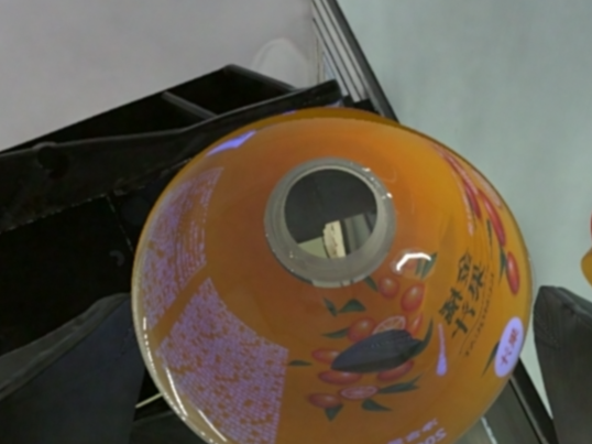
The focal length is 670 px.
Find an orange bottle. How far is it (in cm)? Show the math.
Pixel: (265, 258)
Edges: (153, 208), (504, 384)
Span in the image = √((504 - 153)² + (384 - 208)²) = 393 px
Real span ≈ 6.0 cm
Distance from the camera = focal length × real span / span in the image = 670 × 6.0 / 393 = 10.2 cm
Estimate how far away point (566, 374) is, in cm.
12.7
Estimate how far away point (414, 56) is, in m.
0.54
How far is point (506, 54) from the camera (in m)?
0.39
